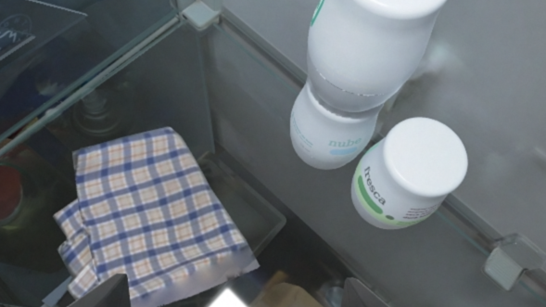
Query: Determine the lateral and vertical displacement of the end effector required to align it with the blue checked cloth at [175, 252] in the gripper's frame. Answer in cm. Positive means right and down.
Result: -4.8, 8.6
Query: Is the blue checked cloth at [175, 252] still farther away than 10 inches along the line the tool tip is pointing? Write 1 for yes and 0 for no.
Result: 0
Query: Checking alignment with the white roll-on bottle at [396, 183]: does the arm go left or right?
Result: right
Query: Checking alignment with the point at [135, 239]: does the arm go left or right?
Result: left
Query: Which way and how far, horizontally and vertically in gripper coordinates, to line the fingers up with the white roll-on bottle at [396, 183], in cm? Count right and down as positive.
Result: 7.8, 2.4
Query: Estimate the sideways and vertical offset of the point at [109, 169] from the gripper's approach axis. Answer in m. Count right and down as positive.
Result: -0.093, 0.044
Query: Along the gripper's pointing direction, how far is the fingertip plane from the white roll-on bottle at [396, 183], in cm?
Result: 10.5
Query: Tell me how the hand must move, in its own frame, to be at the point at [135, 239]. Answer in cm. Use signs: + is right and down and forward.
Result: -7.3, 8.0, 13.9
